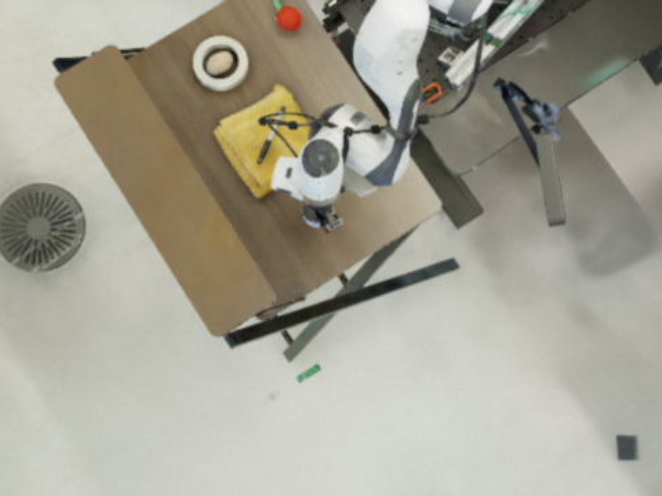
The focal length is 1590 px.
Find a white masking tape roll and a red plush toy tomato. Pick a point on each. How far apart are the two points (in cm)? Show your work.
White masking tape roll: at (197, 65), depth ~ 332.1 cm
Red plush toy tomato: at (286, 17), depth ~ 331.3 cm
Offset across the image ~ 21.0 cm
Depth offset = 332.1 - 331.3 = 0.8 cm
Straight-line distance = sqrt(offset across the image**2 + depth offset**2) = sqrt(21.0**2 + 0.8**2) = 21.0 cm
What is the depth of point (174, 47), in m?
3.355
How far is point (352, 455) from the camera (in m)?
3.880
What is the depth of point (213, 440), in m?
3.891
